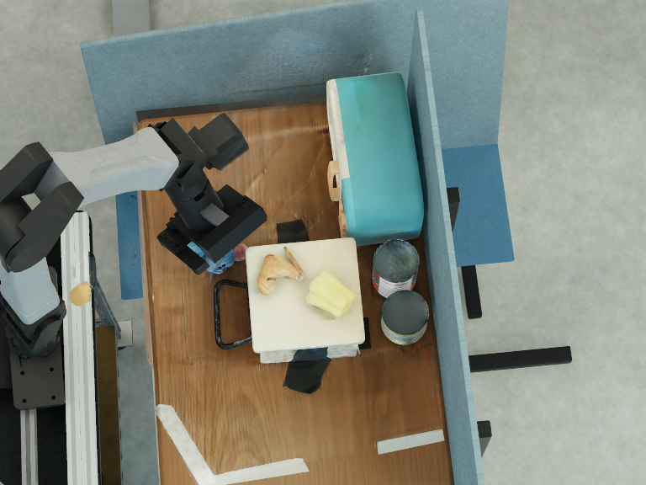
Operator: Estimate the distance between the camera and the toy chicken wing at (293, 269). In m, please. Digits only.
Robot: 2.06
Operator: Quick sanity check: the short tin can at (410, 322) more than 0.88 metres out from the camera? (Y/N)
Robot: Y
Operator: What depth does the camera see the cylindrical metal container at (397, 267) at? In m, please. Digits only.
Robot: 2.10
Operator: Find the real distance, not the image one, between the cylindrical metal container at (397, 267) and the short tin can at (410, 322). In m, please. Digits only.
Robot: 0.08
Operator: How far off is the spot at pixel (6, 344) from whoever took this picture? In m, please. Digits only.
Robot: 2.14
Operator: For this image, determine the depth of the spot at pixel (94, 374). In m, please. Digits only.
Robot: 2.16
